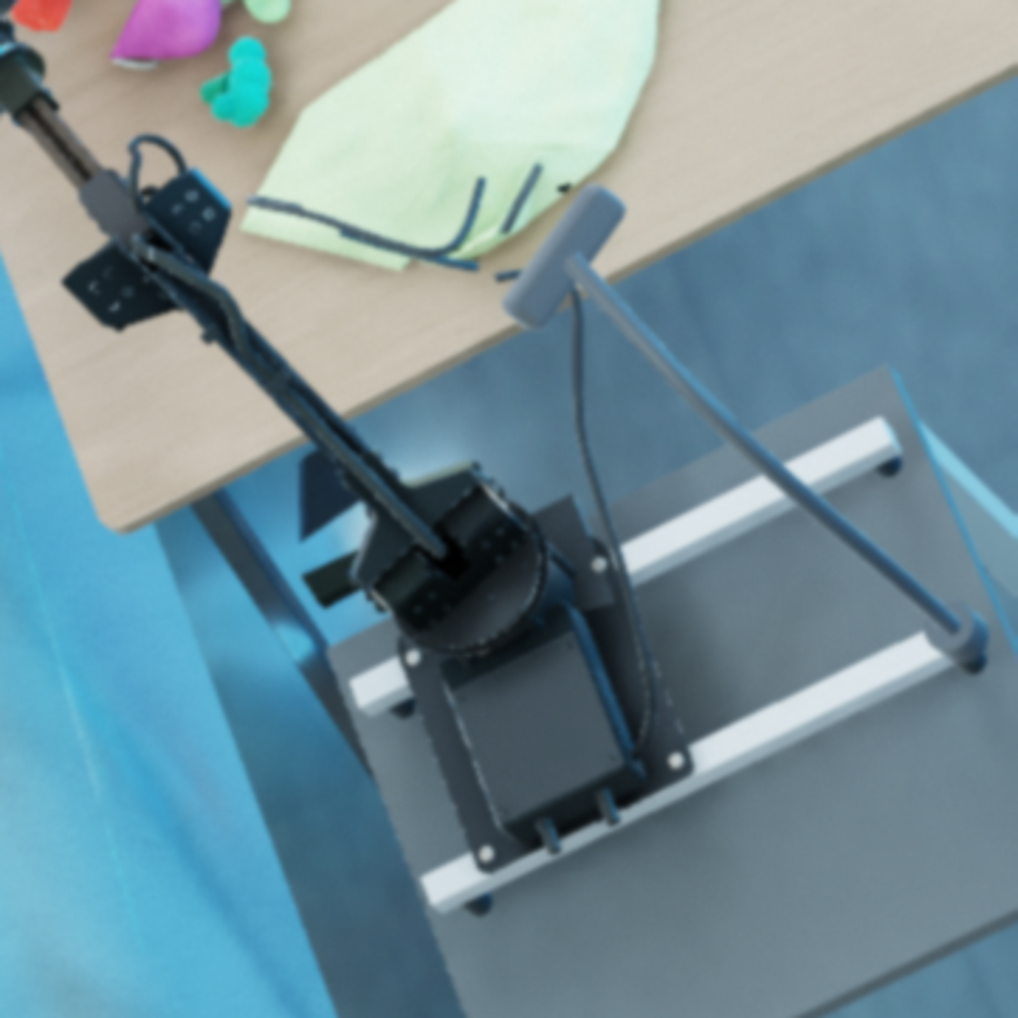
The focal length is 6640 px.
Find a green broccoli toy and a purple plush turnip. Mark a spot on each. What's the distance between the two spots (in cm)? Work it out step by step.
Green broccoli toy: pixel (229, 94), depth ≈ 425.8 cm
Purple plush turnip: pixel (179, 23), depth ≈ 428.0 cm
Difference across the image ≈ 5.6 cm
Depth difference = 428.0 - 425.8 = 2.2 cm
Straight-line distance = √(difference across the image² + depth difference²) = √(5.6² + 2.2²) = 6.0 cm
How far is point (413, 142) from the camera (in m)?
4.20
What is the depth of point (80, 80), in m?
4.34
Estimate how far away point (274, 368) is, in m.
3.96
